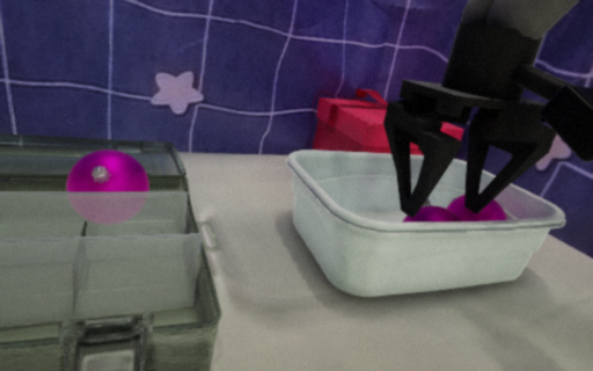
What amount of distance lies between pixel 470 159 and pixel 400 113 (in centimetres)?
10.1

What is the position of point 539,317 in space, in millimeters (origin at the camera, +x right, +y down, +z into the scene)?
(194, 105, 312)

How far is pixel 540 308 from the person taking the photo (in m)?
0.323

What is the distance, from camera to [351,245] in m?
0.280

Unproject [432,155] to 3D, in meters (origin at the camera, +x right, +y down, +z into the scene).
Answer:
(0.093, -0.020, 0.266)

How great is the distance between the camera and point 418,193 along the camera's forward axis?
296mm

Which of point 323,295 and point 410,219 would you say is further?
point 410,219

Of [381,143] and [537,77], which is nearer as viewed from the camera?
[537,77]

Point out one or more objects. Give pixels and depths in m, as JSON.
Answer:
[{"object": "white plastic bin", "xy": [343, 196], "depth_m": 0.422}, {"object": "magenta ornament ball", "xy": [131, 176], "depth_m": 0.290}, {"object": "red gift box", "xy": [363, 125], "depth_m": 0.469}]

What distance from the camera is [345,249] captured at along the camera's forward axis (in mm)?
284

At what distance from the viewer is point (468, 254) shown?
315 mm

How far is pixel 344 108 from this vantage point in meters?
0.522

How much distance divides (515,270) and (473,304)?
6.4cm

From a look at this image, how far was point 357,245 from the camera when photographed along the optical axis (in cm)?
27.8

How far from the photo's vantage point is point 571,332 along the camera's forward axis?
0.300 metres

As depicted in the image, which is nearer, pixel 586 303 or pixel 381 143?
pixel 586 303

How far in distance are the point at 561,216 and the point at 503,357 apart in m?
0.139

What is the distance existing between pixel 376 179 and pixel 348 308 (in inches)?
7.11
